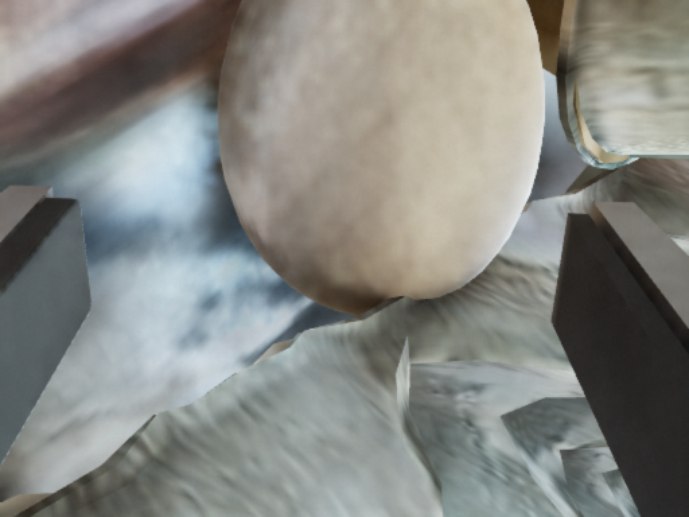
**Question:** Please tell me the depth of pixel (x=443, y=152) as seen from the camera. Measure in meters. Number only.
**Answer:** 0.087

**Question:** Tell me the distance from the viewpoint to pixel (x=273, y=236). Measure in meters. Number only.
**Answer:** 0.100

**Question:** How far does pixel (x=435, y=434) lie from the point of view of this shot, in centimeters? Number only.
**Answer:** 14.0

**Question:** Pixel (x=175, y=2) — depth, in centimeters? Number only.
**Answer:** 9.3

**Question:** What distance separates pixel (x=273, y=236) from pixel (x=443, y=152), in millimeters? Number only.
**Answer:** 25

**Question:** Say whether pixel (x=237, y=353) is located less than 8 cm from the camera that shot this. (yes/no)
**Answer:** No

